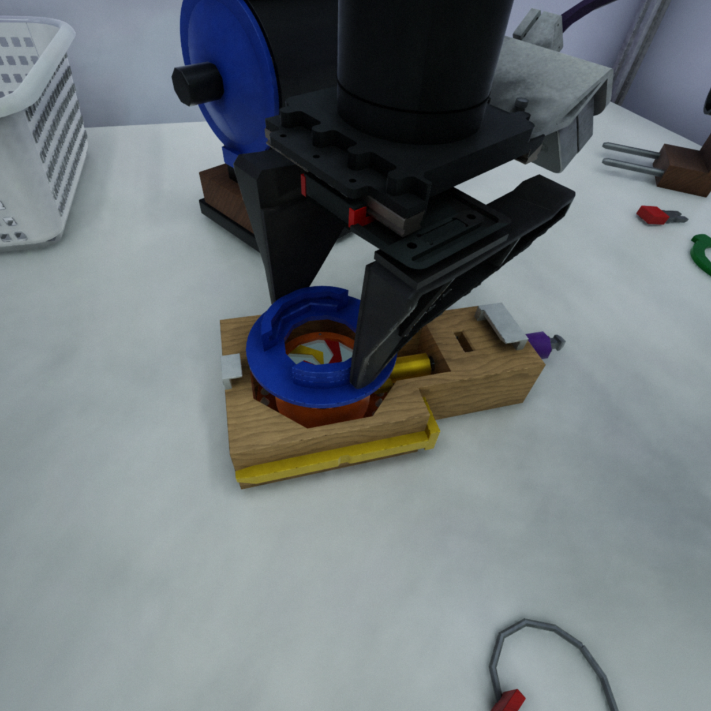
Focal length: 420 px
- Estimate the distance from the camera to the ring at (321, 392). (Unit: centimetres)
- 20.2 cm.
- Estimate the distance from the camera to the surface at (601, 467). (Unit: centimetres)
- 24.5 cm.
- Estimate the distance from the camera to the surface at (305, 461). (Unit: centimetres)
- 21.0 cm.
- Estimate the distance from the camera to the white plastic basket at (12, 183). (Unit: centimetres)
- 30.0 cm.
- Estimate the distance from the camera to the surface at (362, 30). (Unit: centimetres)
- 12.9 cm.
